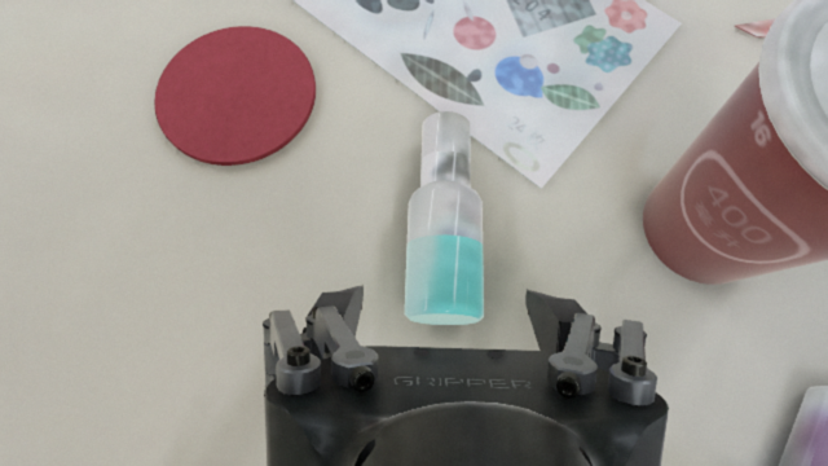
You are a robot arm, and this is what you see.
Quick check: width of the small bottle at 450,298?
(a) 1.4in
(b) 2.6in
a
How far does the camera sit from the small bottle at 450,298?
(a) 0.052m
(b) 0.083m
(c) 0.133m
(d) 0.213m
d
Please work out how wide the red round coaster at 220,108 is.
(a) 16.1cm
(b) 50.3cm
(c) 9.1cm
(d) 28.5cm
c
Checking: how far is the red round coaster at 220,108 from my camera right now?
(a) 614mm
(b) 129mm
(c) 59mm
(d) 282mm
d
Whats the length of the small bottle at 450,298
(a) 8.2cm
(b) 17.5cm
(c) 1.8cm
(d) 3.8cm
a
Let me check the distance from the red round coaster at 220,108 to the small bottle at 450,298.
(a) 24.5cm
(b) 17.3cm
b
